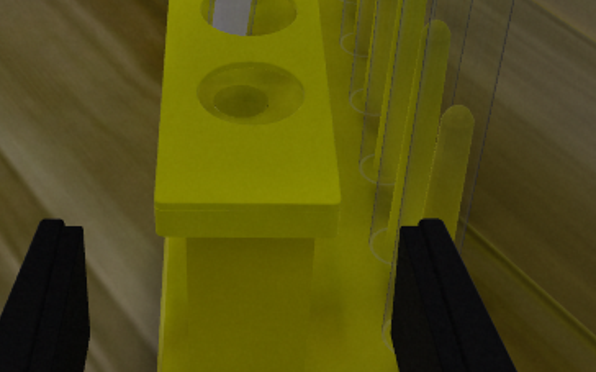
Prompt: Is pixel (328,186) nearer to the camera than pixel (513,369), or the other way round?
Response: pixel (513,369)

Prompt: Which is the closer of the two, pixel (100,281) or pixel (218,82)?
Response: pixel (100,281)

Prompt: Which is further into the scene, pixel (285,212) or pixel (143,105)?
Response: pixel (143,105)

